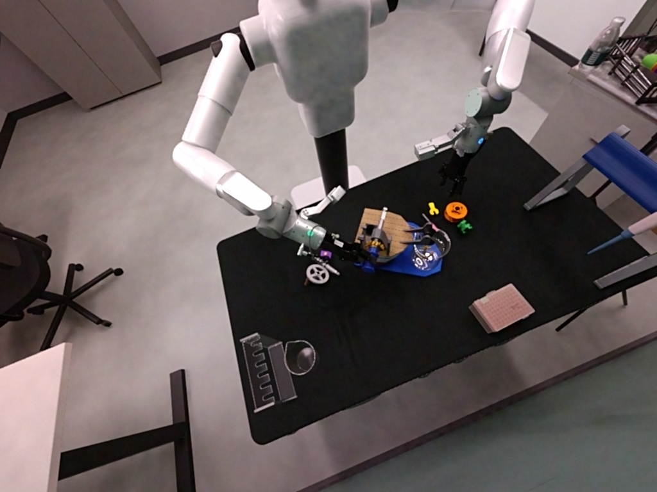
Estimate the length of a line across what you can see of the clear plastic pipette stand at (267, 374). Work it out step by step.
Real size ≈ 15.4 cm
Edge pixels: (256, 333), (276, 405)
Apparent size = √((276 - 256)² + (405 - 333)²) = 75 px
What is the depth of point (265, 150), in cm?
222.0
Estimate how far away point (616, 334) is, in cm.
126.7
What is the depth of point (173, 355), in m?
1.549
